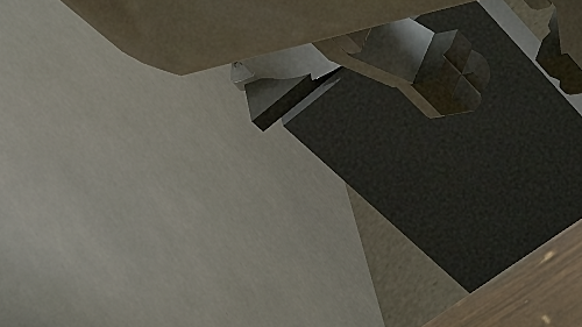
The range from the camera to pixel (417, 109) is 2.4 ft.
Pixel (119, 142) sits 5.2 ft from the camera.
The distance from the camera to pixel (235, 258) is 5.4 ft.
